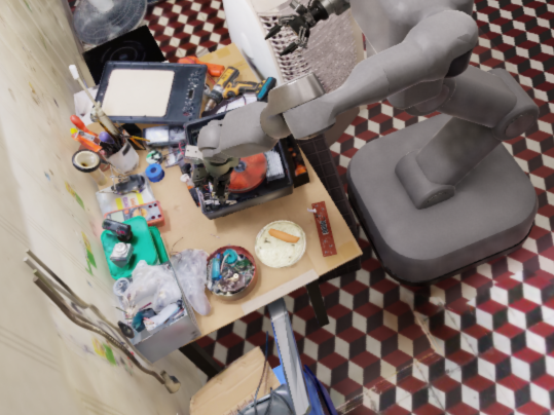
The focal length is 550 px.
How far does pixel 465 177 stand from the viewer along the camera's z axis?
1986 mm

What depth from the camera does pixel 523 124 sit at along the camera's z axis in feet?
5.632

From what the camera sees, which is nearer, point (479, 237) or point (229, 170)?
point (229, 170)

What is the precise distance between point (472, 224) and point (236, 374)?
0.946 m

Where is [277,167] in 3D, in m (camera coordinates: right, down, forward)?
(0.000, -0.116, 1.621)

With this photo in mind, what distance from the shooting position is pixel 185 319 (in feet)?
4.603

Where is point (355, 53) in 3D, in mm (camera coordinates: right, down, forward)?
(325, -640, 2283)

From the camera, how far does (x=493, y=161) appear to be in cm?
199.8

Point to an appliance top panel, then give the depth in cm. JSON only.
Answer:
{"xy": [142, 100], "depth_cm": 185.8}

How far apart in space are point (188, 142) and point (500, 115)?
3.136 ft

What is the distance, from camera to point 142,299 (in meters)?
1.460

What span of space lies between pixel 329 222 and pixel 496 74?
0.733 meters

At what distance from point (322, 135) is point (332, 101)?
108.3 centimetres

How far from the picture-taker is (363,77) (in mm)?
1041

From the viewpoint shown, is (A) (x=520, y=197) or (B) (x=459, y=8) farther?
(A) (x=520, y=197)

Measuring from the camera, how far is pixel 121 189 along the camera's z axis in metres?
1.742

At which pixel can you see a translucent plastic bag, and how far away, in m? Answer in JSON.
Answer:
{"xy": [184, 265], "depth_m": 1.539}

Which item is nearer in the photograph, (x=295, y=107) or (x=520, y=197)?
(x=295, y=107)

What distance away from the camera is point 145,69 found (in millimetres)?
1951
